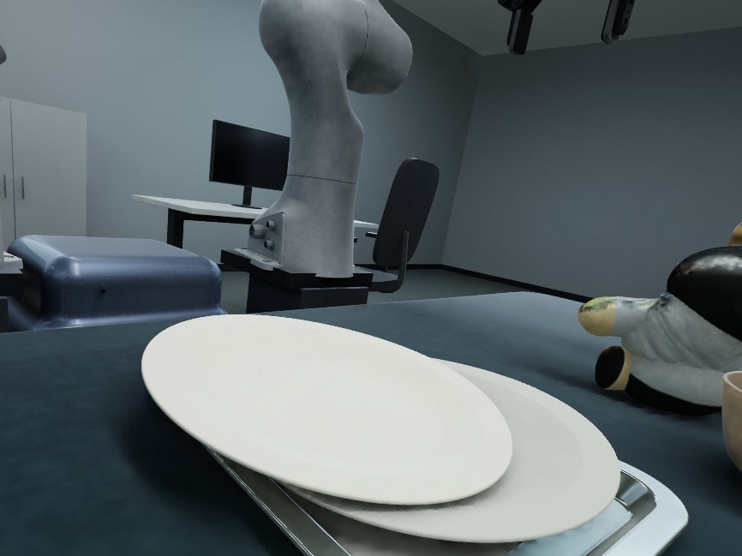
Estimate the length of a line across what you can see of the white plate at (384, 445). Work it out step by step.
True size: about 19.0 cm
Opposite edges: (141, 359), (511, 458)
Size in the image = sqrt((511 - 141)^2 + (458 - 359)^2) = 383 px
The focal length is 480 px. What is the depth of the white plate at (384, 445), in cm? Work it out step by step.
Distance from the camera = focal length * true size / size in the image = 480 * 19.0 / 383 = 23.8 cm
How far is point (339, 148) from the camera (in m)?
0.685
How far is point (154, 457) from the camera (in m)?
0.232
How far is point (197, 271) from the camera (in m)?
0.635
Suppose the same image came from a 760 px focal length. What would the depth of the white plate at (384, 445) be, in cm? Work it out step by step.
Distance from the camera = focal length * true size / size in the image = 760 * 19.0 / 383 = 37.7 cm
